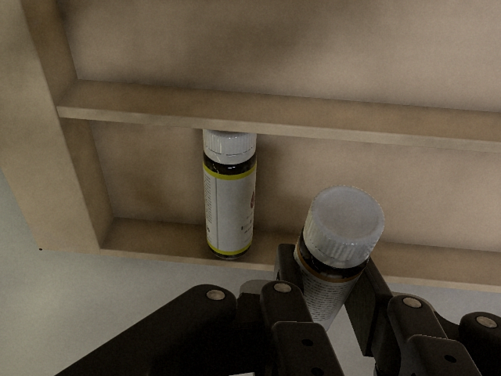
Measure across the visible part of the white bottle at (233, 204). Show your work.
True span ≈ 2.3 cm
Opposite edges: (205, 204), (254, 204)
Apparent span = 254 − 205 = 49 px
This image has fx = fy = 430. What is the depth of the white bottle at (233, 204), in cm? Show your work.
Distance = focal length × true span / apparent span = 430 × 2.3 / 49 = 20.2 cm
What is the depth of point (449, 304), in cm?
27.9
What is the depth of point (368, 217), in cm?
12.9
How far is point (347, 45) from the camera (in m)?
0.164
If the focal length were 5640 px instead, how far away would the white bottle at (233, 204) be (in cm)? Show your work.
Distance = focal length × true span / apparent span = 5640 × 2.3 / 49 = 264.7 cm
